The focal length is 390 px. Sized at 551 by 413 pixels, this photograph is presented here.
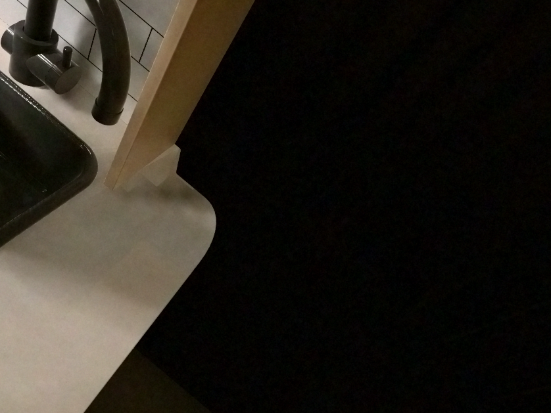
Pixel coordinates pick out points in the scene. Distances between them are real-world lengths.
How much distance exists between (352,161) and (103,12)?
3.093ft

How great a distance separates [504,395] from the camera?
1.212 metres

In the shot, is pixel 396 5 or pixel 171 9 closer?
pixel 171 9

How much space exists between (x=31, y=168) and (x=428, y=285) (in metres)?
1.136

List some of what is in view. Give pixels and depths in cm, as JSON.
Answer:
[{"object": "tap lever", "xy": [66, 71], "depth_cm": 32.3}, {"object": "tap spout", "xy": [108, 23], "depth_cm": 24.7}]

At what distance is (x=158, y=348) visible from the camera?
0.827 meters

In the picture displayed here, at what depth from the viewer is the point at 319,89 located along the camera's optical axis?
1.097 meters

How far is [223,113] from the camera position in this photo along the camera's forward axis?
1271 millimetres

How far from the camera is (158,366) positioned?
2.654ft

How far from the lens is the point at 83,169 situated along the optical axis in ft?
1.065

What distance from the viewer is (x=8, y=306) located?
9.62 inches

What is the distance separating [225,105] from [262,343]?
0.723 metres

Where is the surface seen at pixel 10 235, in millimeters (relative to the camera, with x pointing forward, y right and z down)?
(262, -184, 20)

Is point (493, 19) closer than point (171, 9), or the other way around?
point (171, 9)

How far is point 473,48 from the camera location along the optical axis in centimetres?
86.9

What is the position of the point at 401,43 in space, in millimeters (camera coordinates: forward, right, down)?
(910, 290, -382)

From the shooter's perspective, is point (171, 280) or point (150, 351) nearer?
point (171, 280)

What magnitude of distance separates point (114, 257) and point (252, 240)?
0.833 m
